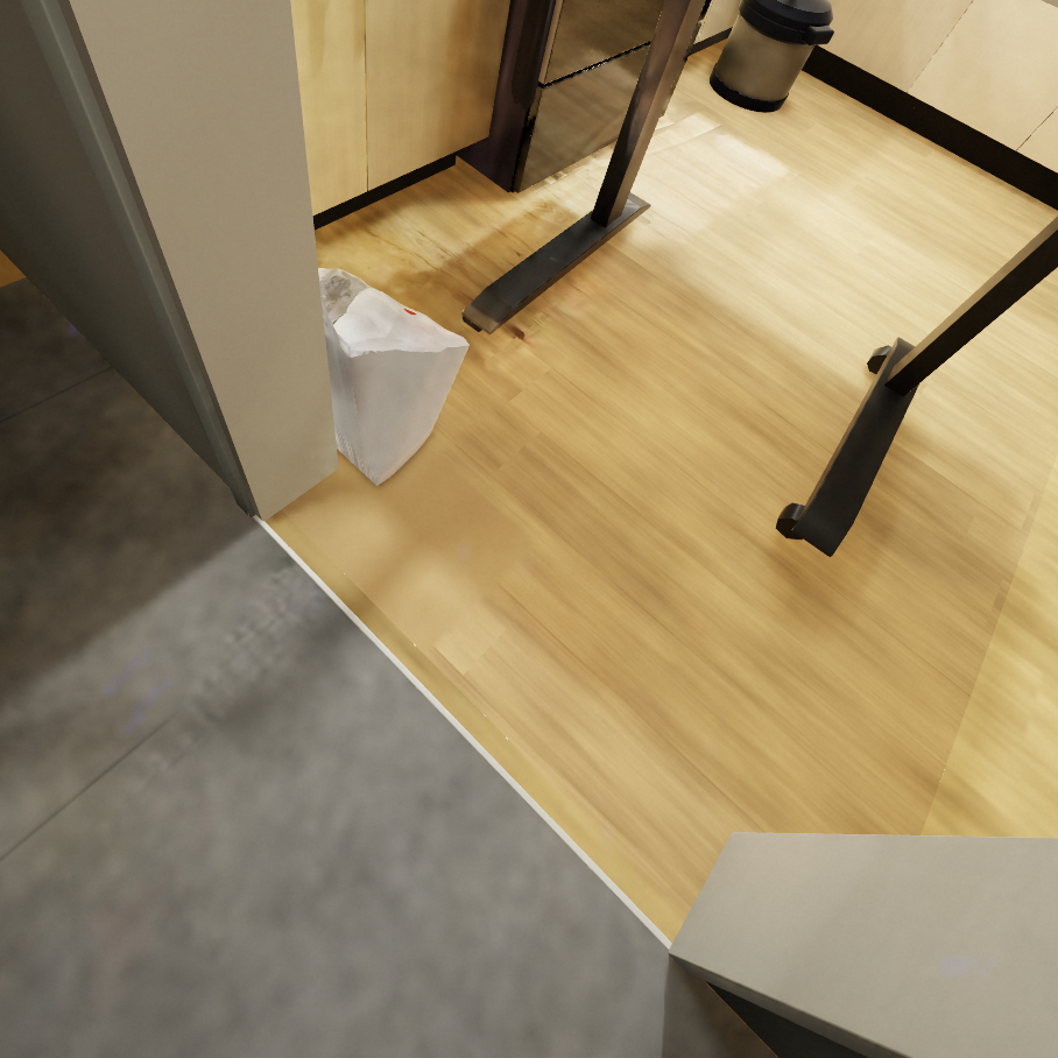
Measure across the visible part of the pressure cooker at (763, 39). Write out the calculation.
Real span ≈ 26.9 cm
Endpoints: (731, 28), (808, 55)
Apparent span = √((808 - 731)² + (55 - 28)²) = 82 px
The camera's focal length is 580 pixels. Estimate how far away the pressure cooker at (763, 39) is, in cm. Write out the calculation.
Distance from the camera = focal length × real span / apparent span = 580 × 26.9 / 82 = 190.3 cm
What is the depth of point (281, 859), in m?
0.74
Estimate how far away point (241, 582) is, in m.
0.91
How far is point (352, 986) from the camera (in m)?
0.69
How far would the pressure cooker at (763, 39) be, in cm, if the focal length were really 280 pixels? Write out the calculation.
Distance from the camera = focal length × real span / apparent span = 280 × 26.9 / 82 = 91.9 cm
